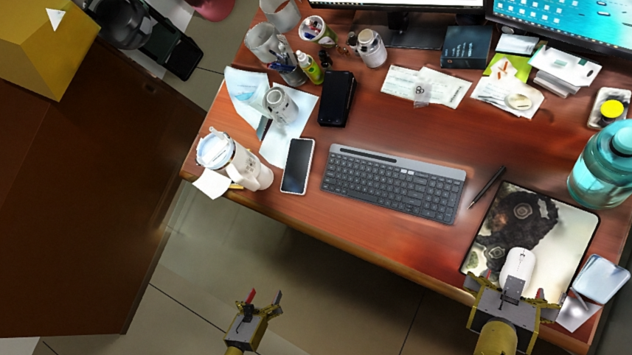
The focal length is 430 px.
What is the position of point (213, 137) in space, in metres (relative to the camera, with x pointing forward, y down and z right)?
(1.080, -0.102, -0.259)

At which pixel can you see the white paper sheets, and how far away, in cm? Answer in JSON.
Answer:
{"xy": [271, 141], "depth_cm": 130.9}

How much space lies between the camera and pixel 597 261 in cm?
90.0

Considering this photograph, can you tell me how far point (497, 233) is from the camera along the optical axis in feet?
3.331

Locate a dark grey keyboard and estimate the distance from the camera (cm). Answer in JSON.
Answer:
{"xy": [417, 182], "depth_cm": 109.8}

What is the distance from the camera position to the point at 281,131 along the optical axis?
4.281ft

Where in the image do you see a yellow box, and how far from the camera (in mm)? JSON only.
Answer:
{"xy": [29, 35], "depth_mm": 1297}

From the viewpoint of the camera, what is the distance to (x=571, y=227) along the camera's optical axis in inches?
38.03

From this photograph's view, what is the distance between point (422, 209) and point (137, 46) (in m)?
1.606

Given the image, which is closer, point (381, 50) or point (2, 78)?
point (381, 50)

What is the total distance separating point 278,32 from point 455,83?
54.6cm

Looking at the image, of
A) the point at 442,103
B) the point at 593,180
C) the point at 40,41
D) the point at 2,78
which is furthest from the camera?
the point at 2,78

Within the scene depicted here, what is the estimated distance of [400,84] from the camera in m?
1.201

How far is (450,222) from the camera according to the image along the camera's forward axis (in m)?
1.053

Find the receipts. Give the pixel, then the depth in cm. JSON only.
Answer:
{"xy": [397, 82], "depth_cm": 120.6}

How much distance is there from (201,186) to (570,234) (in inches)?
38.49

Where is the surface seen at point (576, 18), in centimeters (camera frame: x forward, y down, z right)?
(91.9, -32.8, 53.3)

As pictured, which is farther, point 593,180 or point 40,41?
point 40,41

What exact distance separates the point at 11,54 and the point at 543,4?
60.79 inches

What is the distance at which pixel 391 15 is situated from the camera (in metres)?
1.206

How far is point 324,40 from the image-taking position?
4.135 ft
